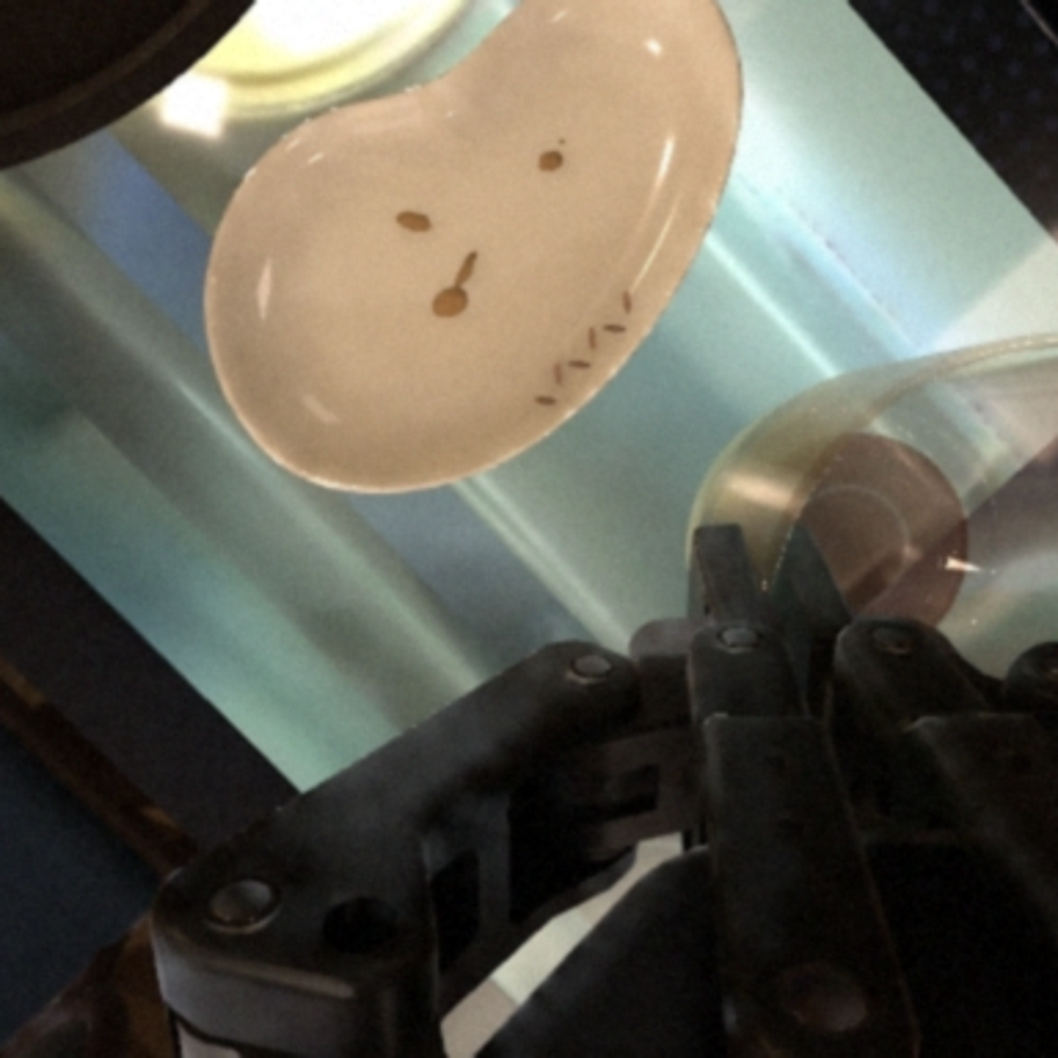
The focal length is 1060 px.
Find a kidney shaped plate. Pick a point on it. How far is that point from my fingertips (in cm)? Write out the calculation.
Where the fingertips would meet: pixel (744, 579), depth: about 17.0 cm
Kidney shaped plate: pixel (541, 210), depth: about 34.5 cm
Ahead = object depth - fingertip depth = 34.5 - 17.0 = 17.5 cm
Right of the fingertips: about -3.2 cm
Down from the fingertips: about -11.2 cm
Distance = sqrt(ahead^2 + right^2 + down^2) = sqrt(17.5^2 + (-3.2)^2 + (-11.2)^2) = 21.0 cm
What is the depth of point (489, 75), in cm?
33.4
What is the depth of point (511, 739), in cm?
10.6
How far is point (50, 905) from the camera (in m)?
1.181
